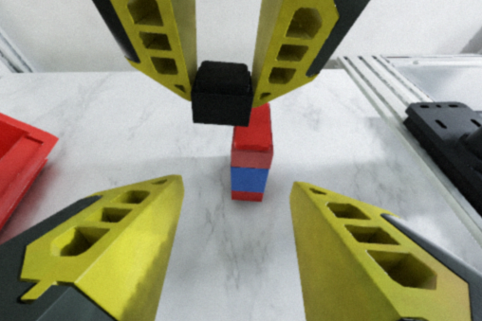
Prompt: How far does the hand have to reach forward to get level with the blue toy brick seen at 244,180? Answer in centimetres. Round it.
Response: 5 cm.

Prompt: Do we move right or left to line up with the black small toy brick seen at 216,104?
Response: Left, judging by the image.

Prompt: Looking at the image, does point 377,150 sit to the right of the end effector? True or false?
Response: true

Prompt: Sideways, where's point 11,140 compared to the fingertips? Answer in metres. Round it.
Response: Something like 0.26 m left.

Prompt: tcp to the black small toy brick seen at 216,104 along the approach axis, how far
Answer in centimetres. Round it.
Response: About 2 cm along the axis.

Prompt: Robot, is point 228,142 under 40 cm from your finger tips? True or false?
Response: true

